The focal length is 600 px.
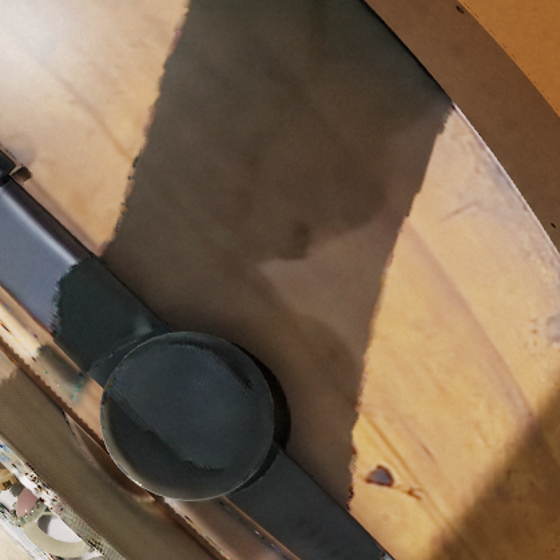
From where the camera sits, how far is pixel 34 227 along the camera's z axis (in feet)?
0.486

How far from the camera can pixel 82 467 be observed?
14.4cm

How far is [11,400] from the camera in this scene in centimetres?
13.9

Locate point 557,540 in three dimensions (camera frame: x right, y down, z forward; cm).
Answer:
(9.4, 7.9, 16.9)

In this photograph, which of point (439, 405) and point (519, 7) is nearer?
point (439, 405)

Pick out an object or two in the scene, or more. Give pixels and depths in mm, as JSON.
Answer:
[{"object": "pink stone ring", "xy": [28, 501], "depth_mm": 143}, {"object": "black smartwatch", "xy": [215, 429], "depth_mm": 147}]

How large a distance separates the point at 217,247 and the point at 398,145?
2.14 inches

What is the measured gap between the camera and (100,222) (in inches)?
5.99

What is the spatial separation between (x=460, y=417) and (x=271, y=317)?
0.199 ft

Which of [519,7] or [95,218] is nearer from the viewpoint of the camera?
[95,218]

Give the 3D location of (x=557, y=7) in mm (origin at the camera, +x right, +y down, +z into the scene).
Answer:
(130, -131, 243)

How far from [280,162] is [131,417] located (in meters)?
0.076

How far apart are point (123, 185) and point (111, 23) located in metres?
0.045

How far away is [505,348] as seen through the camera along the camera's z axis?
0.524 ft

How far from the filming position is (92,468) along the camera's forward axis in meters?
0.147

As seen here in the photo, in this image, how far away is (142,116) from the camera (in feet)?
0.489

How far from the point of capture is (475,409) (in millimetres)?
162
